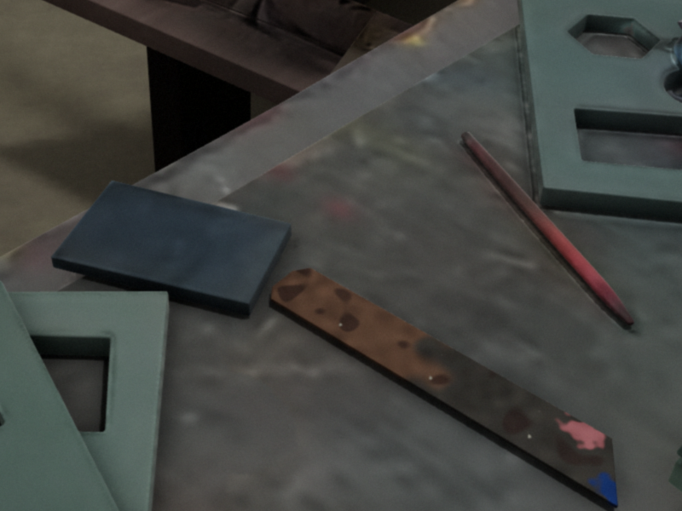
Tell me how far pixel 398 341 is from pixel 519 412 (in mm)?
38

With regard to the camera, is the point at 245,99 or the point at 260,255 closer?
the point at 260,255

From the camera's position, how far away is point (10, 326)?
283 mm

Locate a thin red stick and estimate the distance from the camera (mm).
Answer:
(582, 267), 328 mm

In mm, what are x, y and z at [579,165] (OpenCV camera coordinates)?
(76, -29, 360)

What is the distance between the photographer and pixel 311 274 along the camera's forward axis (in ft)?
1.058

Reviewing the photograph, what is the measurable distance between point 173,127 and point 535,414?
3.379ft

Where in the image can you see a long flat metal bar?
(490,399)

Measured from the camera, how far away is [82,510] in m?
0.243

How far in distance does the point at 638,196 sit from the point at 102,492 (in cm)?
19.1

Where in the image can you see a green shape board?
(589,88)

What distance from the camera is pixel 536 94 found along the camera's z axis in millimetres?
390

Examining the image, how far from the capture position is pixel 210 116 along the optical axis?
4.266 feet

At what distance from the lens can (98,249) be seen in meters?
0.322

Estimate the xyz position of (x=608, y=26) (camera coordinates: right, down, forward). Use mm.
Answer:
(104, -89, 438)

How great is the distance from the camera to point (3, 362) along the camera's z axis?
0.274m

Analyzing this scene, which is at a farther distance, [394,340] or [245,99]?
[245,99]

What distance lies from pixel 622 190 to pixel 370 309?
0.312 ft

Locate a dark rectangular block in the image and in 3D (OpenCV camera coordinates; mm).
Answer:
(223, 276), at (-33, 6, 316)

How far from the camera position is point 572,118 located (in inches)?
14.97

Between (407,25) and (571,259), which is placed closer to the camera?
(571,259)
